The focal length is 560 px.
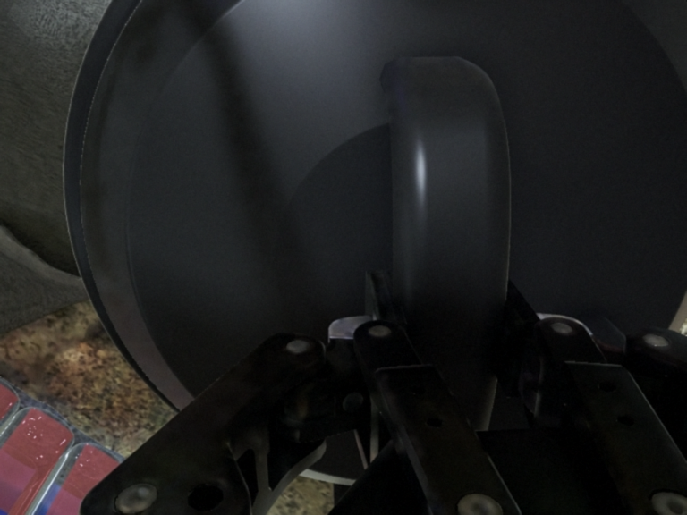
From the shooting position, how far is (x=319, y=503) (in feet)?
1.985

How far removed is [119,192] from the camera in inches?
7.53

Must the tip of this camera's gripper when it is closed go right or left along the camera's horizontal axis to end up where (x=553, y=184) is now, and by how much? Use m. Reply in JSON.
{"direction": "right", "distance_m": 0.041}

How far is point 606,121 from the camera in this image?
0.587 ft

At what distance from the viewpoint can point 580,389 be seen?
0.096 m

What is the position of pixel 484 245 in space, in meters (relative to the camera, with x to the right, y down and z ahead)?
(0.035, -0.003, 0.137)

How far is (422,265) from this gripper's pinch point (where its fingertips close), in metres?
0.037

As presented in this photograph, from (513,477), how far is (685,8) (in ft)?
0.605

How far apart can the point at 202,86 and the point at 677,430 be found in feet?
0.520

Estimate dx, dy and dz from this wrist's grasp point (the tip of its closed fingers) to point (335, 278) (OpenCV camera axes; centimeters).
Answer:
(-3.0, -0.6, 1.7)

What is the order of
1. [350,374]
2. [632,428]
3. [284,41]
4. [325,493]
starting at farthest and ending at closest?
[325,493], [284,41], [350,374], [632,428]

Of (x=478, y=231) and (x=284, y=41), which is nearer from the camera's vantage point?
(x=478, y=231)

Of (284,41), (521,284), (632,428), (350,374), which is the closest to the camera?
(632,428)

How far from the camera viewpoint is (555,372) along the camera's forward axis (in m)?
0.108

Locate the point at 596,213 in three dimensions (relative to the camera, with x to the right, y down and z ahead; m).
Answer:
(0.084, -0.015, 0.187)

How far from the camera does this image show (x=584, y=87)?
17.5cm

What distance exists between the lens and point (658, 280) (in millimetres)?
202

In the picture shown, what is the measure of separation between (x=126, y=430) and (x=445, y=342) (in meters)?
0.506

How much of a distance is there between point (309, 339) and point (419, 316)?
0.033m

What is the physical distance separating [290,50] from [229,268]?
0.074 metres

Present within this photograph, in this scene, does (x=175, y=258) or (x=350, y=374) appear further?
(x=175, y=258)

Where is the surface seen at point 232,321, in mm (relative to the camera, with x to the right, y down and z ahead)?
(-40, 23, 199)

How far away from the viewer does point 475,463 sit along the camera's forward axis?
0.261 ft

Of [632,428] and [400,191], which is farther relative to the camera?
[400,191]

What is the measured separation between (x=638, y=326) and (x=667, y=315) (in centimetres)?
1.2

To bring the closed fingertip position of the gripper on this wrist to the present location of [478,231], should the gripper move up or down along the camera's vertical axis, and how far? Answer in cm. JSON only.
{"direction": "up", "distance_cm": 1.9}

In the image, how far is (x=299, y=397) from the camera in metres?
0.117
